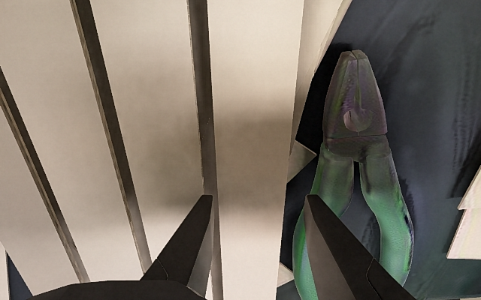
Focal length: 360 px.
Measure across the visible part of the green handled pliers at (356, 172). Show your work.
True span ≈ 3.2 cm
Endpoints: (313, 183), (393, 164)
Apparent span = √((393 - 313)² + (183 - 164)²) = 82 px
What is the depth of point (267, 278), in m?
0.17
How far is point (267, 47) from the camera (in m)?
0.11
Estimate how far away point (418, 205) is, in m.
0.17
